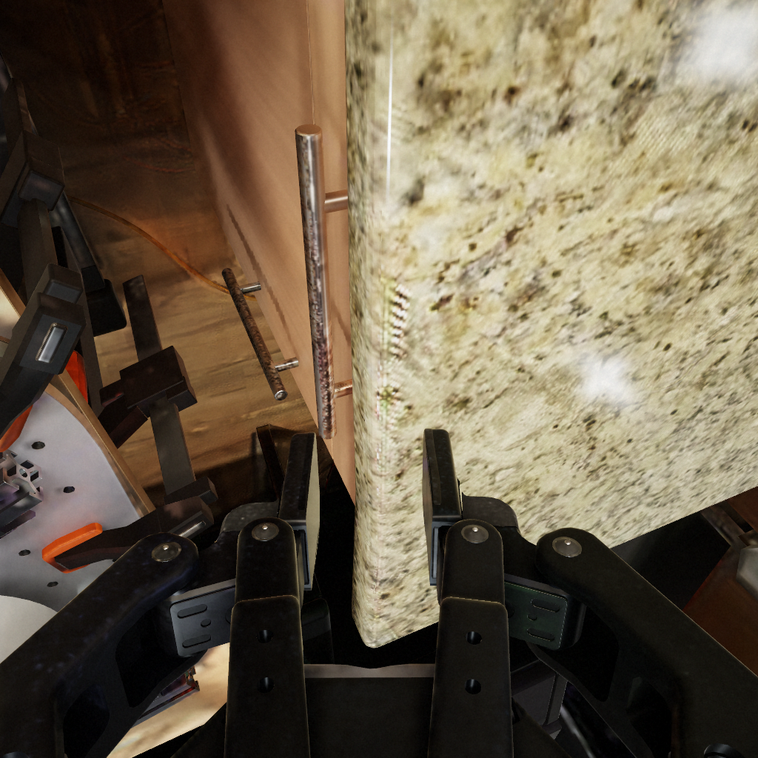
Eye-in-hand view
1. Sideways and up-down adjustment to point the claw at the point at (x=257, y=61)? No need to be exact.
Left by 8 cm; up by 10 cm
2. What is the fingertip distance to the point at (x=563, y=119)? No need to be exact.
14 cm
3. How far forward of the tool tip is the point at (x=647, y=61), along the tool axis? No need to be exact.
10 cm
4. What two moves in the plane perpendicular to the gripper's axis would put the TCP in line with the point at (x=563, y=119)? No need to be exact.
Right by 7 cm; up by 8 cm
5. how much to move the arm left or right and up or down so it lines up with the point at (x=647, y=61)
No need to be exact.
Right by 9 cm; up by 10 cm
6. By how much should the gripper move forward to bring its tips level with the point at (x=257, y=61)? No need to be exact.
34 cm
